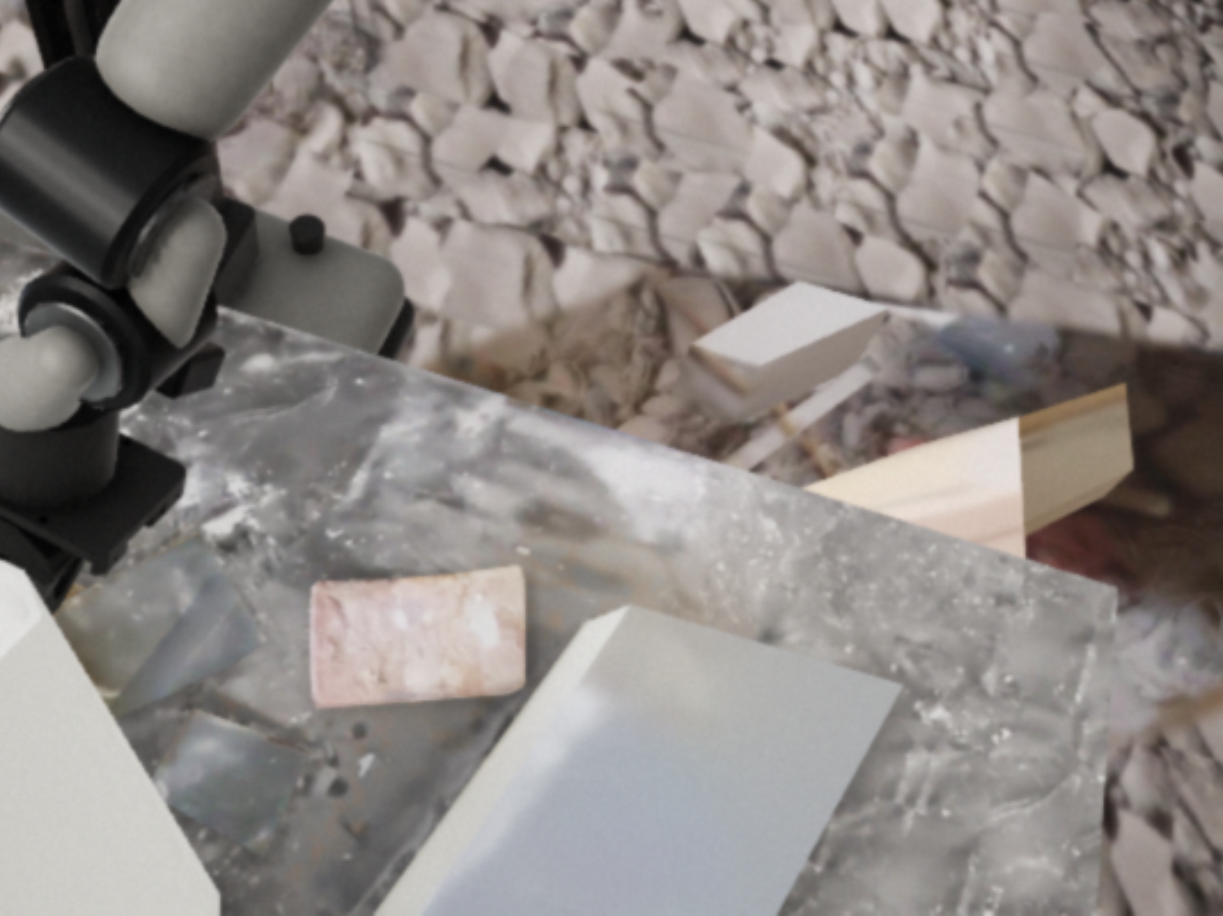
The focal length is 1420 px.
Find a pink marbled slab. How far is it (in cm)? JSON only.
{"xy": [483, 620], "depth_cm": 73.3}
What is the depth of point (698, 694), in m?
0.69
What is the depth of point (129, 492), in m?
0.61
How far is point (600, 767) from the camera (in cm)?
66.7
